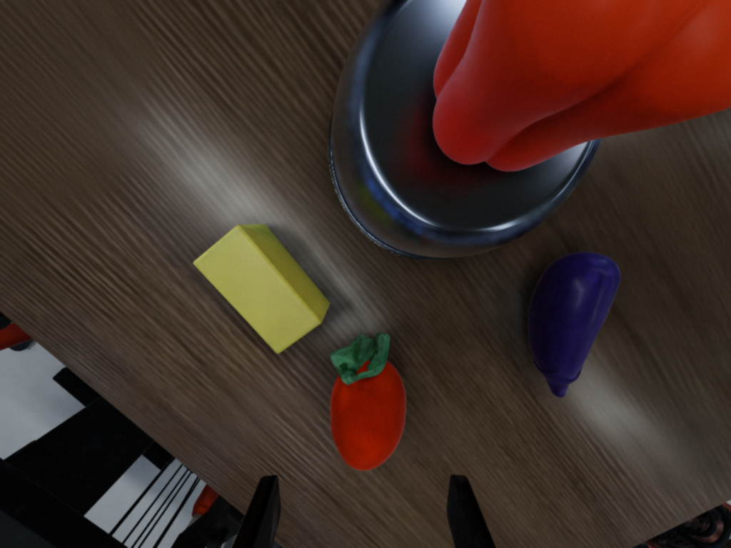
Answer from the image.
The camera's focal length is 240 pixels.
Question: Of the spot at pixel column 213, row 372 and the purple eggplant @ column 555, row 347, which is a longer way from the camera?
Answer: The spot at pixel column 213, row 372.

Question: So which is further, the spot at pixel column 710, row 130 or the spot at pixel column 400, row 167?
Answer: The spot at pixel column 710, row 130.

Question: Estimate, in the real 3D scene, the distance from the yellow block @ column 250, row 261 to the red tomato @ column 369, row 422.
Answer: 9.3 centimeters.

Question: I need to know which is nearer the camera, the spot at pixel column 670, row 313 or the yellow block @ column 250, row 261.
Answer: The yellow block @ column 250, row 261.

